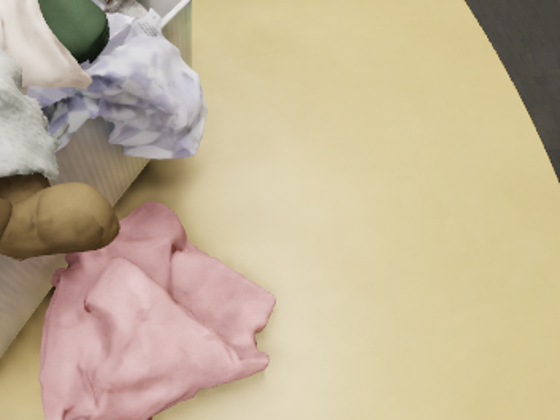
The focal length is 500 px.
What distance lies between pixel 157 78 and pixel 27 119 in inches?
3.89

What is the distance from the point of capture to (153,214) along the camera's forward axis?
0.44 metres

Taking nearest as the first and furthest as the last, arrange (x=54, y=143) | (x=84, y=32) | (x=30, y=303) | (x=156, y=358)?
1. (x=54, y=143)
2. (x=84, y=32)
3. (x=156, y=358)
4. (x=30, y=303)

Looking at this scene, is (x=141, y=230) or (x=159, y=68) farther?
(x=141, y=230)

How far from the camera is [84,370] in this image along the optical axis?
0.33 metres

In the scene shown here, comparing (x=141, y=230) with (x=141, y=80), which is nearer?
(x=141, y=80)

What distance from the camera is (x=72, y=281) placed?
1.193 ft

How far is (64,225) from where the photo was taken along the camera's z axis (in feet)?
0.70

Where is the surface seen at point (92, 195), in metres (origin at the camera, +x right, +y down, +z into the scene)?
(-0.087, -0.008, 0.224)

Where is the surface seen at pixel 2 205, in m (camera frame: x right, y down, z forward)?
(-0.132, -0.006, 0.216)

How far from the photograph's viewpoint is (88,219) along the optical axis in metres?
0.22

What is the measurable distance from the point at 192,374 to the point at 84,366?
79 millimetres

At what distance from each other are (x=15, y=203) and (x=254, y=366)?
224 mm

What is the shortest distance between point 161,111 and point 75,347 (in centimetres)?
18.3

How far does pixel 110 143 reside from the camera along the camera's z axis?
37.8cm

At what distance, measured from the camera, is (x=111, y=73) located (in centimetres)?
30.6

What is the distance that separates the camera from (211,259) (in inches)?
16.29
